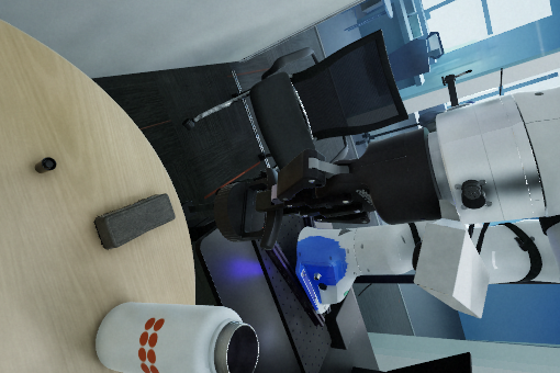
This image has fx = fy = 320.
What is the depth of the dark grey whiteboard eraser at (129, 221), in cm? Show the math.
Actual size ≈ 12.7 cm
Endpoints: (97, 235), (171, 204)
Apparent size = √((171 − 97)² + (235 − 204)²) = 80 px
Distance = focal length × actual size / apparent size = 320 × 12.7 / 80 = 50.8 cm
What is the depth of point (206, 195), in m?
1.675
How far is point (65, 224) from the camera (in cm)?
44.9
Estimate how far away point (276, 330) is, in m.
0.769
